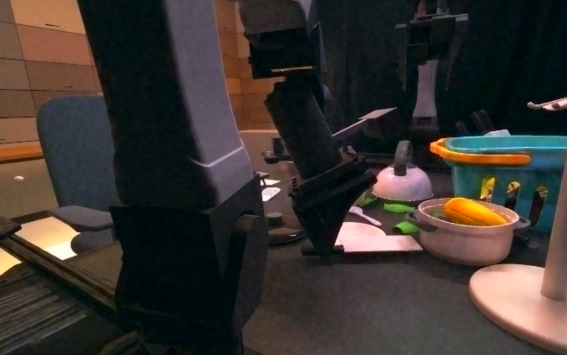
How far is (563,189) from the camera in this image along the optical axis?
265 millimetres

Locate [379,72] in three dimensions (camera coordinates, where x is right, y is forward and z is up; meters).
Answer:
(0.347, 1.117, 0.375)

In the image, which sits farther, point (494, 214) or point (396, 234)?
point (396, 234)

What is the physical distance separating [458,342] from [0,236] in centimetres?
63.0

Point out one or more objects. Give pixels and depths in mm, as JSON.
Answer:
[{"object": "white round stand", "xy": [551, 322], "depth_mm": 255}, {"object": "white toy pot", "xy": [487, 245], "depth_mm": 355}]

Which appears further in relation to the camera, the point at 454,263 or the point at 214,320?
the point at 454,263

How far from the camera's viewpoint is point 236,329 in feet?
0.545

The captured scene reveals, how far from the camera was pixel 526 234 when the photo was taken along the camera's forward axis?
454mm

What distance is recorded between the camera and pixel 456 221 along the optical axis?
41.3cm

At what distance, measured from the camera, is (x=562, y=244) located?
269 mm

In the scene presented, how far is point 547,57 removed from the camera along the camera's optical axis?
0.849 m

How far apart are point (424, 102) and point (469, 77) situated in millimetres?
261

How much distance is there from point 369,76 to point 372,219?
2.510 ft

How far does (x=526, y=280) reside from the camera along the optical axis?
1.029ft

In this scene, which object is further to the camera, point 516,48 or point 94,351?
point 516,48

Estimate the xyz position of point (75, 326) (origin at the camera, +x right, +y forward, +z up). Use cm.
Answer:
(-20.4, 30.3, -14.7)

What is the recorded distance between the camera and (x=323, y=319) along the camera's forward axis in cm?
29.2

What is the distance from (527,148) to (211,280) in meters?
0.447
